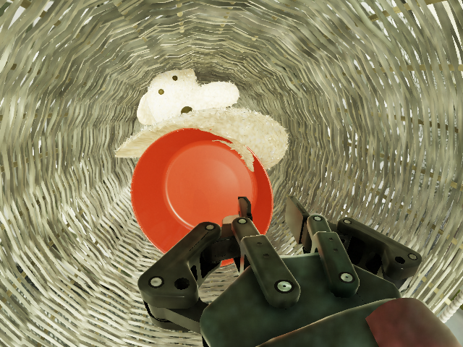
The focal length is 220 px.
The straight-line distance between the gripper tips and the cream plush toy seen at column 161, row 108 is 12.7 centimetres.
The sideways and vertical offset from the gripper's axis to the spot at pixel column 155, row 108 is 9.5 centimetres left and 7.9 centimetres up.
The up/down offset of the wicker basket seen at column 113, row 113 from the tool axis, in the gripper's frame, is 7.8 centimetres up.
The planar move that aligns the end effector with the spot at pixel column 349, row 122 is 16.9 centimetres right and 6.5 centimetres up.
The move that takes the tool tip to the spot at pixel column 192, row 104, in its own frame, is 6.5 centimetres left, 8.1 centimetres up and 6.6 centimetres forward.
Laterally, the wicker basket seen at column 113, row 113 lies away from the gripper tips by 13.8 centimetres left.
